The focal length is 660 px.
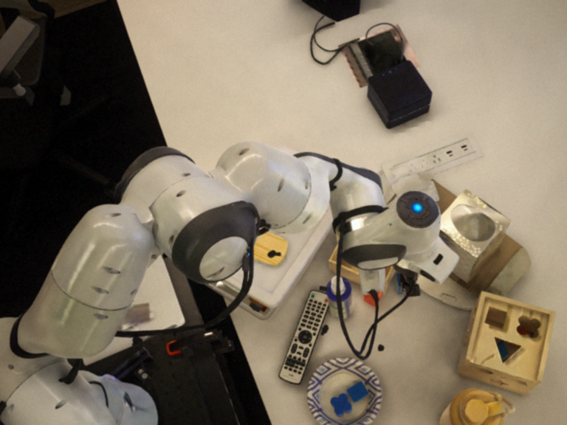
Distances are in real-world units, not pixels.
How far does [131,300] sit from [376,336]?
0.711m

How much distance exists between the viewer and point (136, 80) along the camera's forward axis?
8.906ft

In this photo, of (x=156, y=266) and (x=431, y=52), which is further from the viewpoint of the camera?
(x=431, y=52)

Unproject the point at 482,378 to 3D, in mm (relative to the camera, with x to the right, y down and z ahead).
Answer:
(398, 333, 1326)

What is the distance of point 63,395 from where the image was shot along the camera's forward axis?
858mm

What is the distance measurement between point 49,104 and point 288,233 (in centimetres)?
143.0

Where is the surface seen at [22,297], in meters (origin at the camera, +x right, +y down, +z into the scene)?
(-0.930, 0.304, 2.371)

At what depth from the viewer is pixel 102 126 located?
2638 millimetres

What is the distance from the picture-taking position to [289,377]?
4.513 feet

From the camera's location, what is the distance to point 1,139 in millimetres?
2084

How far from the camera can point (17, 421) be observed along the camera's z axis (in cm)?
85.2

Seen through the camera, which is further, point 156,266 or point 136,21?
point 136,21

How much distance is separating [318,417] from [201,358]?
0.262 m

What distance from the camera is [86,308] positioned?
0.801m

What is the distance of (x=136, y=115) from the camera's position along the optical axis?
8.667 ft

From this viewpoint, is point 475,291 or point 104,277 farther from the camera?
point 475,291

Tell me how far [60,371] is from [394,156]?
3.161 feet
